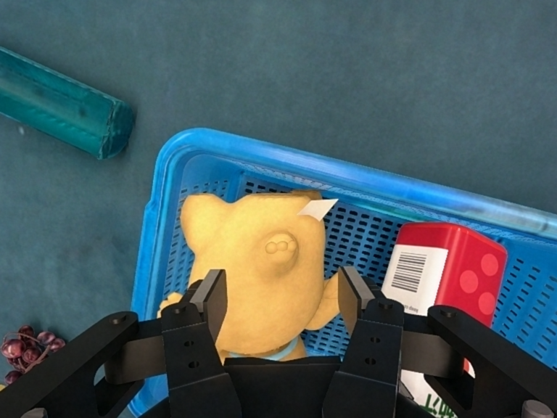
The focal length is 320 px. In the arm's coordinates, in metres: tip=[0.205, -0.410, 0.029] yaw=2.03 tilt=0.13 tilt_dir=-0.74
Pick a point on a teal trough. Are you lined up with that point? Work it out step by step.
Teal trough: at (53, 109)
Going straight down, the gripper lands at: (291, 250)
Gap right in the picture: about -0.259 m
Gap up in the picture: about 0.103 m
Picture right, in the arm's axes = (cos(yaw), sin(yaw)) = (cos(2.03), sin(2.03)) = (-0.443, 0.896)
Picture up, in the arm's axes = (-sin(yaw), cos(yaw)) = (-0.896, -0.443)
Move = gap right * picture right + gap up * picture up = -0.259 * (-0.443, 0.896) + 0.103 * (-0.896, -0.443) = (0.022, -0.278) m
New position = tip + move = (0.205, -0.410) + (0.022, -0.278) = (0.227, -0.688) m
Distance to move = sqrt(0.022^2 + (-0.278)^2) = 0.279 m
Lined up (within 0.02 m)? 0.279 >= 0.02, so no
